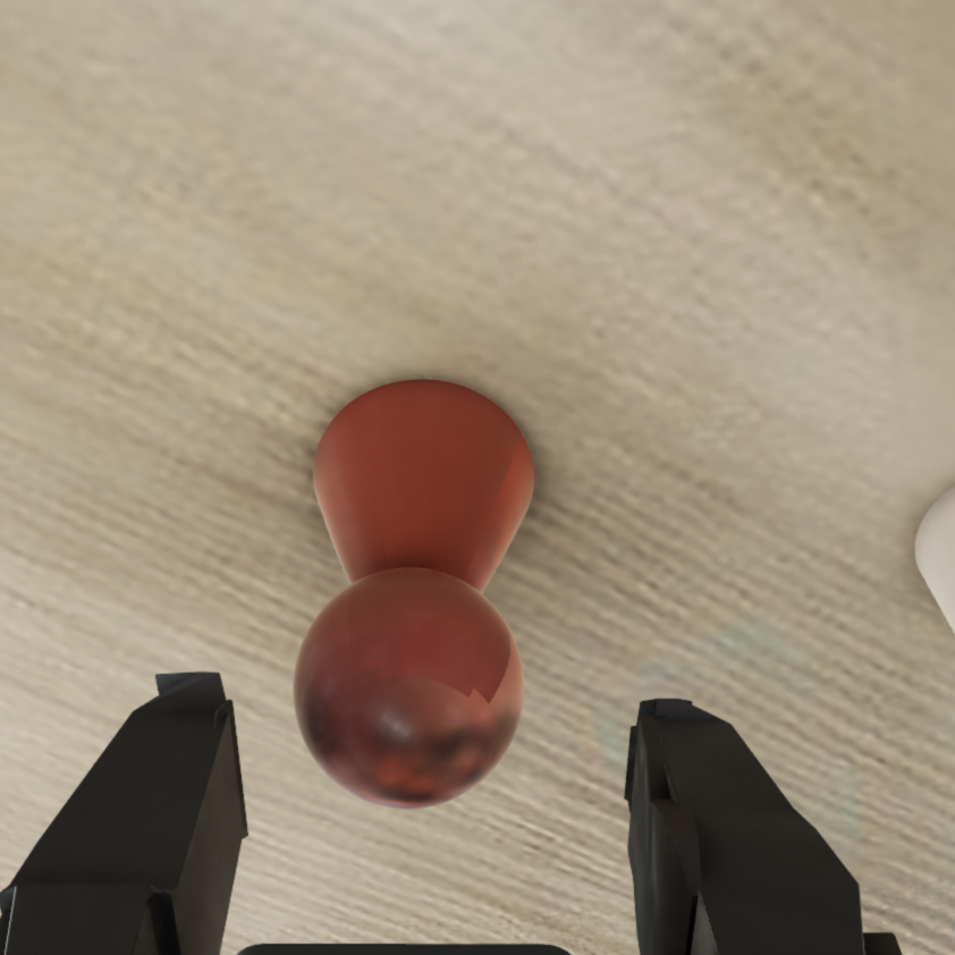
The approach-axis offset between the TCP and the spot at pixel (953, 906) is 68 mm.
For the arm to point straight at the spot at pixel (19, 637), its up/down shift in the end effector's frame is 38 mm down.
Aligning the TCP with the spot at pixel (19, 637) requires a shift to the left.
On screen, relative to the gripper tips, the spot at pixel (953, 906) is lower.
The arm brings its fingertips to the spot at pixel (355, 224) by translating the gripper 14 mm left, 46 mm up and 69 mm forward.
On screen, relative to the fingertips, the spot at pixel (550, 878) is lower.
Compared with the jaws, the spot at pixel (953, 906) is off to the right.
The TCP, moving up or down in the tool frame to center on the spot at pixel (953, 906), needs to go 112 mm down.
